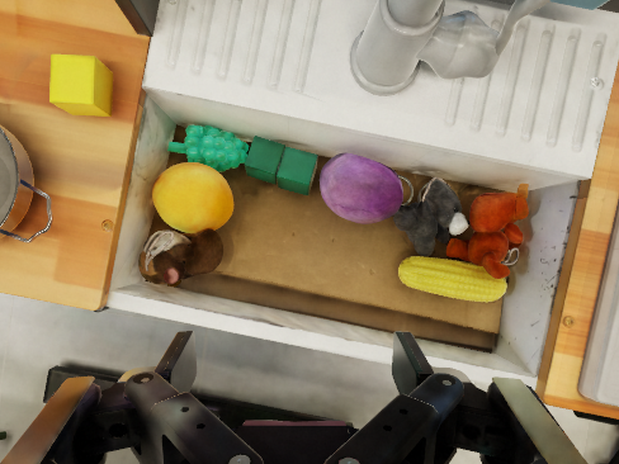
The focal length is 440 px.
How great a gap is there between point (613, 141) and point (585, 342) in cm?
14.5

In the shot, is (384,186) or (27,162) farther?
(384,186)

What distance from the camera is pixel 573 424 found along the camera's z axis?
898 mm

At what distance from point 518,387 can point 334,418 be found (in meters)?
0.816

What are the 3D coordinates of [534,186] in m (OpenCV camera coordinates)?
(0.192, -0.038, 0.383)

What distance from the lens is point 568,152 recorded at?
32.0 cm

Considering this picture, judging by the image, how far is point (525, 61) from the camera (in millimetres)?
321

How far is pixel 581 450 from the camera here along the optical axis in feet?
2.945

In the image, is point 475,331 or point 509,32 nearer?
point 509,32

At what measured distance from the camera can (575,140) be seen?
0.323 meters

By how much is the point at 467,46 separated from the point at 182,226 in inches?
9.43

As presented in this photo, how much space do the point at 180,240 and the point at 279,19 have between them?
7.13 inches

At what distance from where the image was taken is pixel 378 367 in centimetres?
88.7

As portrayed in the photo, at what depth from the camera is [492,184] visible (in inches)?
15.91

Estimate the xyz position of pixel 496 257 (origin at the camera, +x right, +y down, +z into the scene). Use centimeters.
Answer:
(15.7, 2.3, 37.5)

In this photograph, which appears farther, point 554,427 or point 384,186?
point 384,186

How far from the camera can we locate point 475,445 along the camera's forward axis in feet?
0.454
